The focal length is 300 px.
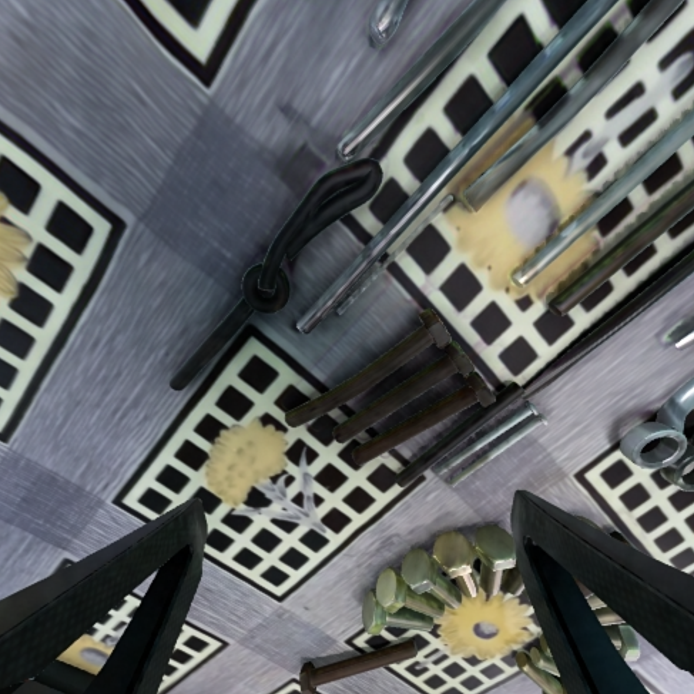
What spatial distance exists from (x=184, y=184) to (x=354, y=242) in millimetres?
67

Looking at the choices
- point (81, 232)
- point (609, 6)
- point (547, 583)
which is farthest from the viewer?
point (81, 232)

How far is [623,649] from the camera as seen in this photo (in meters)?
0.165

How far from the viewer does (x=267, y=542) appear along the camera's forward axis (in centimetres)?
17.2

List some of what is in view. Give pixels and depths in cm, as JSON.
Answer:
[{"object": "dark steel rod", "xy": [681, 204], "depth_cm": 10.7}, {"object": "long metal bar", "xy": [580, 97], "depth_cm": 9.9}, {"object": "long steel rod", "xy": [489, 123], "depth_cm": 10.3}]

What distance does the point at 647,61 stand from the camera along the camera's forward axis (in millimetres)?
103

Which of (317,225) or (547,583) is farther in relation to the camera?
(317,225)

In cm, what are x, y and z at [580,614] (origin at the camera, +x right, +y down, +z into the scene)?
(5.6, 6.4, 6.5)

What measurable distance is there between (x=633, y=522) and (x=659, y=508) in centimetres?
1.5

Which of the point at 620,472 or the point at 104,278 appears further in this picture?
the point at 620,472

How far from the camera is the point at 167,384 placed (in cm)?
14.4

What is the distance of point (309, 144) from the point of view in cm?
11.3

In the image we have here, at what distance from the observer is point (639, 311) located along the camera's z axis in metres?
0.118

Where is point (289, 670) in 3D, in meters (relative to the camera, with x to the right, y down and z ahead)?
(-0.041, 0.241, 0.209)

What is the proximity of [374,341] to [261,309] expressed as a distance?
0.050m

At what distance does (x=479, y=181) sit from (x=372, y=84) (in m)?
0.049

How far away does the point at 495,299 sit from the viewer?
127 millimetres

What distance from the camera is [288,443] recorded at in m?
0.152
